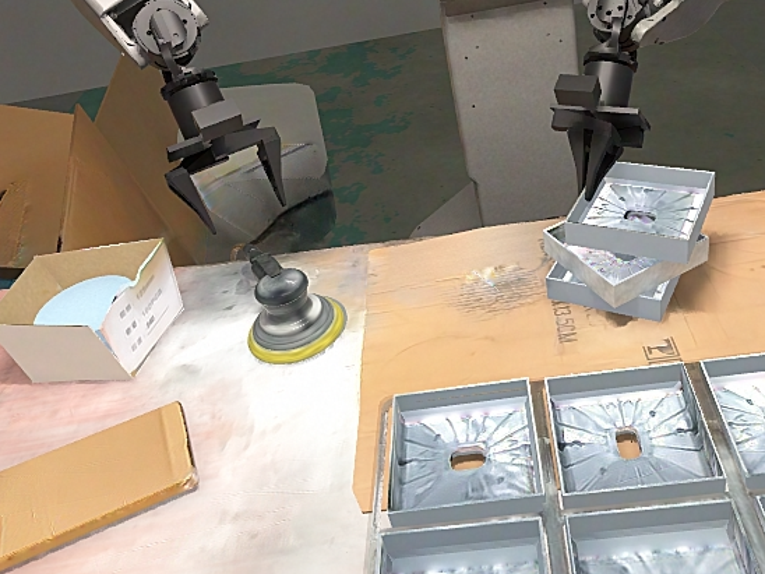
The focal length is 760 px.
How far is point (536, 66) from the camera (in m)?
1.088
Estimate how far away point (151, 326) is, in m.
0.898
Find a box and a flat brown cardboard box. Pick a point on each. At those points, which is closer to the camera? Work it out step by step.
Box: at (662, 197), depth ≈ 86.3 cm
Flat brown cardboard box: at (164, 460), depth ≈ 73.4 cm
Compare the depths: 73.4 < 86.3
Answer: flat brown cardboard box
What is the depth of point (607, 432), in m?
0.688
